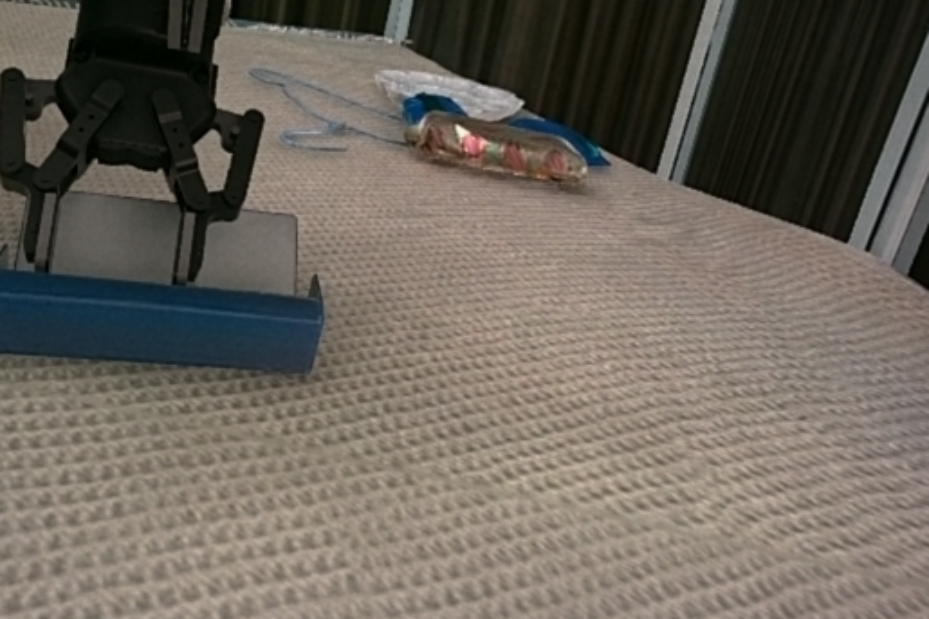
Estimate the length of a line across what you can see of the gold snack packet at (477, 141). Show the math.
Actual size ≈ 17.0 cm
Edge pixels: (408, 128), (586, 164)
Apparent size = √((586 − 408)² + (164 − 128)²) = 182 px
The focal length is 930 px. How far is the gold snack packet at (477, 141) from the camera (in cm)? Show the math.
Depth = focal length × actual size ÷ apparent size = 930 × 17.0 ÷ 182 = 86.9 cm
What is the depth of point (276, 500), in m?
0.373
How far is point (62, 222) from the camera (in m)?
0.523
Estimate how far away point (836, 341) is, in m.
0.640
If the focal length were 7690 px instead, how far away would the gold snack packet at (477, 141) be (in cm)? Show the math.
Depth = focal length × actual size ÷ apparent size = 7690 × 17.0 ÷ 182 = 718.3 cm
